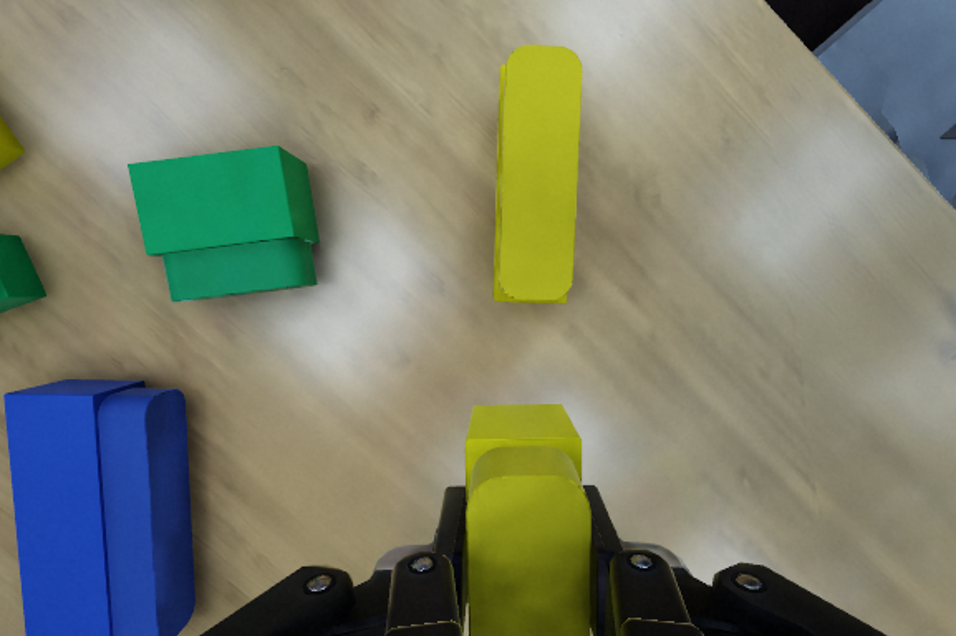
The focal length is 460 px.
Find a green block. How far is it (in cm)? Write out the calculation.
Pixel: (227, 236)
Edge pixels: (217, 152), (235, 296)
Apparent span = √((235 - 217)² + (296 - 152)²) = 145 px
Real span ≈ 6.0 cm
Distance = focal length · real span / apparent span = 460 · 6.0 / 145 = 19.0 cm
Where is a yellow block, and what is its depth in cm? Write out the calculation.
Pixel: (542, 568)
Edge pixels: (467, 533), (591, 533)
Apparent span = 591 - 467 = 124 px
Real span ≈ 2.8 cm
Distance = focal length · real span / apparent span = 460 · 2.8 / 124 = 10.4 cm
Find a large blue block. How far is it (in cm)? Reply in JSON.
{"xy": [111, 451], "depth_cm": 20.7}
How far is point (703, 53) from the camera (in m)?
0.23
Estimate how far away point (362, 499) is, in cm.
24.4
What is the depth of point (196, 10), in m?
0.22
